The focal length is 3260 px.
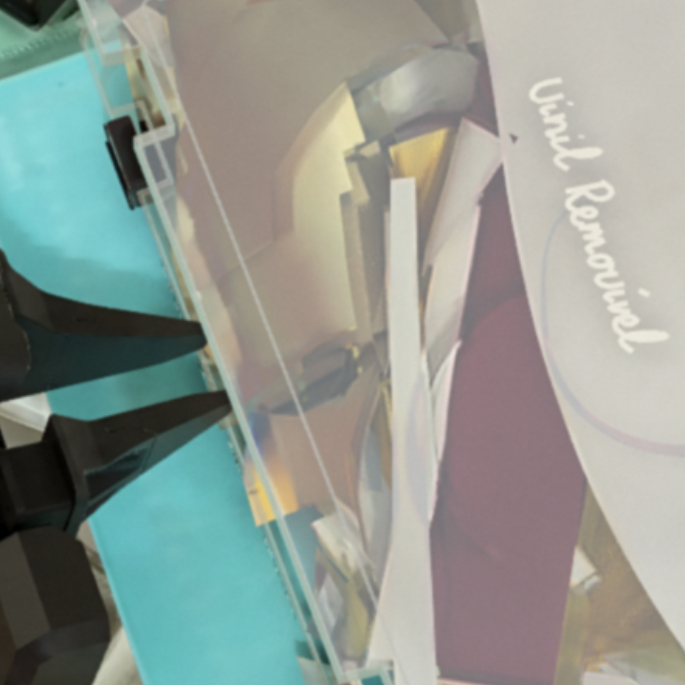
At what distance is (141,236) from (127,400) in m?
0.064

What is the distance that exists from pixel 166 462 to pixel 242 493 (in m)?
0.029

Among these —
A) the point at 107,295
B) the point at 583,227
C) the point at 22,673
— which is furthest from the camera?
the point at 107,295

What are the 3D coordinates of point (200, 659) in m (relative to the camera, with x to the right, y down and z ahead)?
(-0.047, 0.104, 1.075)

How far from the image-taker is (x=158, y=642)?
3.538 feet

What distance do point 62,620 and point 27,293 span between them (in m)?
0.117

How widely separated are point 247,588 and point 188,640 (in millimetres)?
27

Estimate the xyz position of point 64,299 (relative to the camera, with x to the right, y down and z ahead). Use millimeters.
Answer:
(-89, -14, 1042)

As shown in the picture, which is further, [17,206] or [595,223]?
[17,206]

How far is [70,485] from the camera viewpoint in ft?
3.268

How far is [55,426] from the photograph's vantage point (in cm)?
100.0

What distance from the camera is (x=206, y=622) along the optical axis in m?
1.081

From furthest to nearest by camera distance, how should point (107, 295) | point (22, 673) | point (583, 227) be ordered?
point (107, 295), point (583, 227), point (22, 673)

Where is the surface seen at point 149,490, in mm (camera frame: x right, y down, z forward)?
(-65, 50, 1104)

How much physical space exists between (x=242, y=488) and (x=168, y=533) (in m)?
0.029

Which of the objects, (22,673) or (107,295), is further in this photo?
(107,295)

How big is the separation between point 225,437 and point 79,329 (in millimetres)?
93

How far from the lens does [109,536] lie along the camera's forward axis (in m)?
1.097

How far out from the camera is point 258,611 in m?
1.083

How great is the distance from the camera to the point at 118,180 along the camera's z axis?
115.8 centimetres

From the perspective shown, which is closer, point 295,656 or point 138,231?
point 295,656

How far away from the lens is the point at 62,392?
1.123 metres

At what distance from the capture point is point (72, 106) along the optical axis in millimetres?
1173
